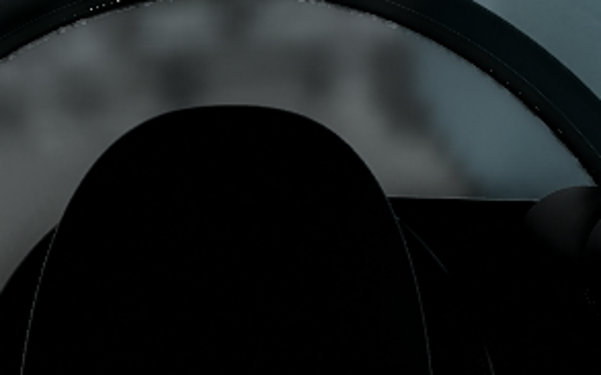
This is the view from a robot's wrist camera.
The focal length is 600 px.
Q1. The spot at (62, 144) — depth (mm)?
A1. 134mm

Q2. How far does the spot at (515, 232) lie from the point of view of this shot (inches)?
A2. 5.1in

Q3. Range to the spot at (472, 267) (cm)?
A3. 12.9cm

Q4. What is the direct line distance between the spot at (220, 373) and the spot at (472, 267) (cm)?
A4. 6.6cm

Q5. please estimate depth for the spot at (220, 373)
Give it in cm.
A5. 8.2cm

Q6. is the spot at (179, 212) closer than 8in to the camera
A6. Yes

